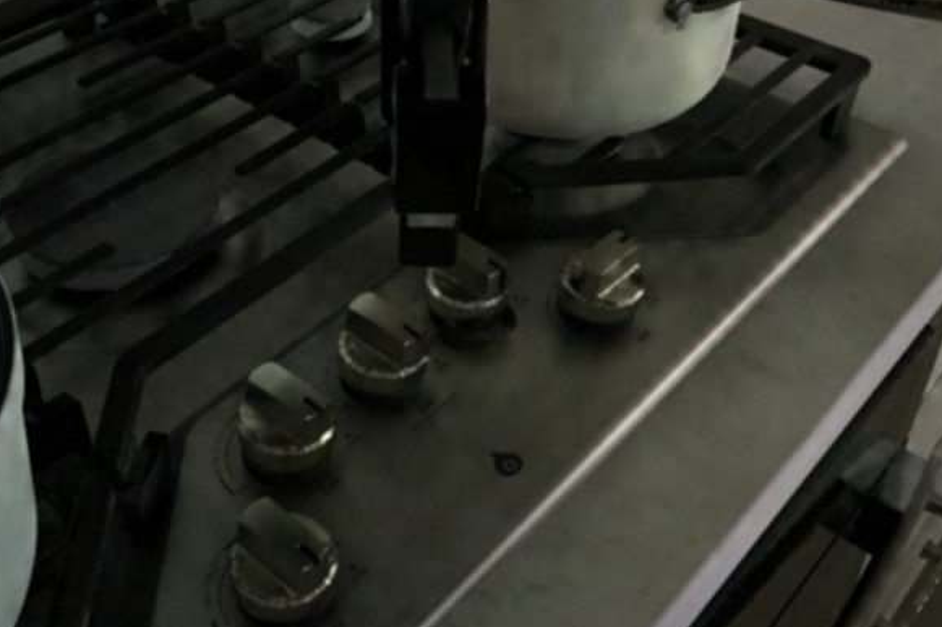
**Question:** Distance between the stove knob near x=289, y=588 and the stove grate near x=88, y=506 please
Report lengths in inches.
**Answer:** around 3.4in

**Question:** How wide is the stove knob near x=289, y=588 where the fingers would close on it? Report lengths in inches.
**Answer:** around 1.7in

**Question:** Give the depth of the stove knob near x=289, y=588 relative to the camera. Report lengths in inches.
**Answer:** around 18.0in

